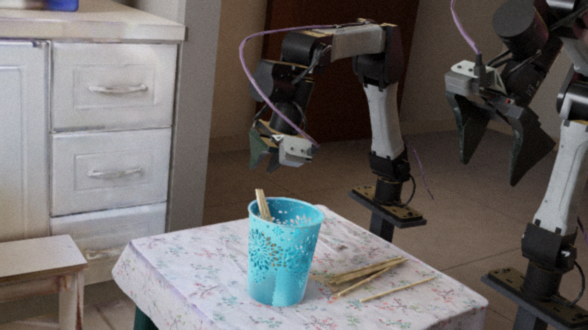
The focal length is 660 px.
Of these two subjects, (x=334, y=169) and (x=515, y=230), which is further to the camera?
(x=334, y=169)

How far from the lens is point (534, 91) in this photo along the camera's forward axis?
91.5 cm

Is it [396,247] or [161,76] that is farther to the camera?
[161,76]

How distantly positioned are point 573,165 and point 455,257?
4.443ft

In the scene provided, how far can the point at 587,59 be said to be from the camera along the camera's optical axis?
1.02m

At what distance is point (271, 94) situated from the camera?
1118 mm

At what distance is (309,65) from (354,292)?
1.373ft

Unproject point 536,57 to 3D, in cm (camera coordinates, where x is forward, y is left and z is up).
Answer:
(90.5, -33.3, 14.8)

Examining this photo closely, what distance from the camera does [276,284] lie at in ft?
3.61

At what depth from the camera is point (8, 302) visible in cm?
167.6

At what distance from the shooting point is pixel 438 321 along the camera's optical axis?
112.3cm

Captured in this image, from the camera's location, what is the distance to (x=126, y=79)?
1624mm

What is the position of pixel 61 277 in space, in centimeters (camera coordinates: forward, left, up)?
(150.4, 53.1, -25.8)

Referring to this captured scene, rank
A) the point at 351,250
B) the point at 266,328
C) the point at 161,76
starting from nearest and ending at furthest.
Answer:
the point at 266,328
the point at 351,250
the point at 161,76

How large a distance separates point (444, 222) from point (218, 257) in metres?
1.68

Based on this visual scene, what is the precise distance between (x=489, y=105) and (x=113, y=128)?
101.2 centimetres

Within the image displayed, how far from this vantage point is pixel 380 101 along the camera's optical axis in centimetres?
141.1

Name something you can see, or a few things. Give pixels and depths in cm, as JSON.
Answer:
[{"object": "teal perforated utensil cup", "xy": [292, 290], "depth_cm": 111.3}, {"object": "side drawer", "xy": [119, 173], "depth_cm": 166.5}, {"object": "small stool", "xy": [50, 274], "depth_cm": 145.9}]
